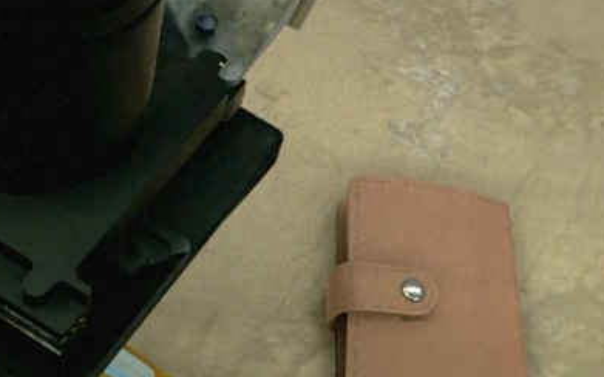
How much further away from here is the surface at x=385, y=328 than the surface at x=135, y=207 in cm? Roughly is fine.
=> 15 cm.
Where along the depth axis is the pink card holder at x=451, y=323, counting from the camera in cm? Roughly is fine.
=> 38 cm.
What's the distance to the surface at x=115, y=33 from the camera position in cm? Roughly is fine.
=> 18 cm.
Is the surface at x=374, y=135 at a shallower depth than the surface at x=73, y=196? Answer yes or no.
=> No.
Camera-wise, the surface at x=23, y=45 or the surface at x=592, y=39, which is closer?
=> The surface at x=23, y=45.
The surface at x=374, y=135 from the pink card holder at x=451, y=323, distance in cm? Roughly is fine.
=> 11 cm.
